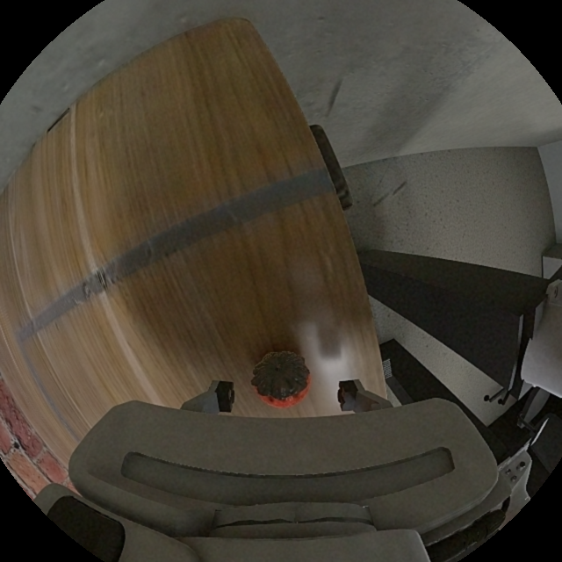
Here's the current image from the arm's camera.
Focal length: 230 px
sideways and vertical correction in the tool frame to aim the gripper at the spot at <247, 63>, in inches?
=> Move the gripper 1.3 in left and 10.5 in up.
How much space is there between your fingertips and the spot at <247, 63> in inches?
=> The gap is 10.6 in.
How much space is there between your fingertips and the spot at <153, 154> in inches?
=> The gap is 8.4 in.
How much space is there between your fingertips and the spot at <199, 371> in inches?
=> The gap is 3.1 in.
